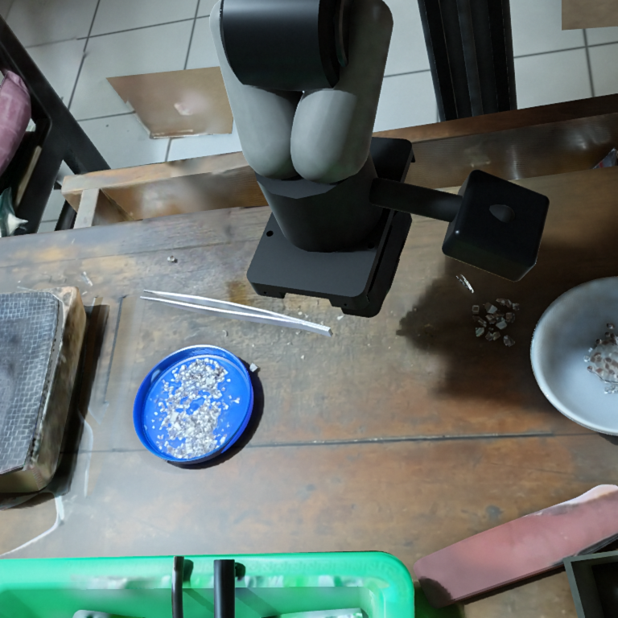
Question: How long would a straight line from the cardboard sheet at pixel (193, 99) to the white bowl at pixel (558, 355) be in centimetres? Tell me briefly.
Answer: Around 163.6 cm.

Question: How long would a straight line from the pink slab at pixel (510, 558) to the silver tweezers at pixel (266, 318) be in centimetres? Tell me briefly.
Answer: Around 22.2 cm.

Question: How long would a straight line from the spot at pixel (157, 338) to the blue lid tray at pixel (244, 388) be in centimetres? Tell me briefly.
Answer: Around 8.5 cm.

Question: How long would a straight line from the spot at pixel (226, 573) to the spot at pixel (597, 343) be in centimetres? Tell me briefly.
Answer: Around 25.0 cm.

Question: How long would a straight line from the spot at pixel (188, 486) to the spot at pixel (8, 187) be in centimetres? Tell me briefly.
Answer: Around 90.9 cm.

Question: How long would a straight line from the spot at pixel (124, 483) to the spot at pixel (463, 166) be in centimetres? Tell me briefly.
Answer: Around 38.9 cm.

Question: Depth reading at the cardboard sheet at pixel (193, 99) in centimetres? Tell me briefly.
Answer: 196.8 cm, roughly.

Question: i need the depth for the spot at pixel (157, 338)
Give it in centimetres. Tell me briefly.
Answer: About 58.5 cm.

